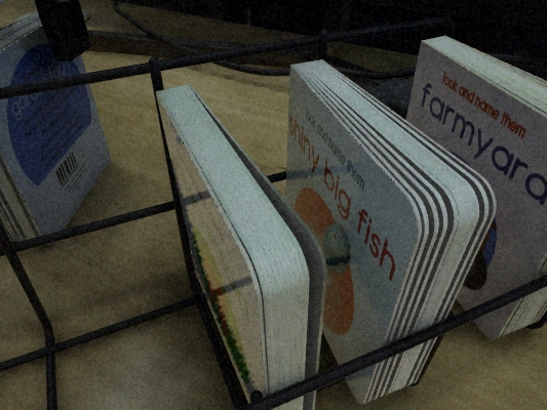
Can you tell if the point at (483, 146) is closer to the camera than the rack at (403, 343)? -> Nope
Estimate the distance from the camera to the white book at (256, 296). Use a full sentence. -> Looking through the camera, the white book at (256, 296) is about 0.087 metres away.
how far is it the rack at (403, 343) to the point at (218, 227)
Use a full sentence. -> The segment joining the rack at (403, 343) and the point at (218, 227) has a length of 0.067 metres.
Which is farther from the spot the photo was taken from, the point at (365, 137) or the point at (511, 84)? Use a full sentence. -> From the camera's viewpoint, the farther of the point at (365, 137) and the point at (511, 84) is the point at (511, 84).
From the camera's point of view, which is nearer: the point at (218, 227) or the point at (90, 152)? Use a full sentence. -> Between the point at (218, 227) and the point at (90, 152), the one closer to the camera is the point at (218, 227).
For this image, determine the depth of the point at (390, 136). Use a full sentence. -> The camera is separated from the point at (390, 136) by 0.121 metres.
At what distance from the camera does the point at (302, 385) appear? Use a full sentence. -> Along the camera's viewing axis, the point at (302, 385) is 0.116 metres out.
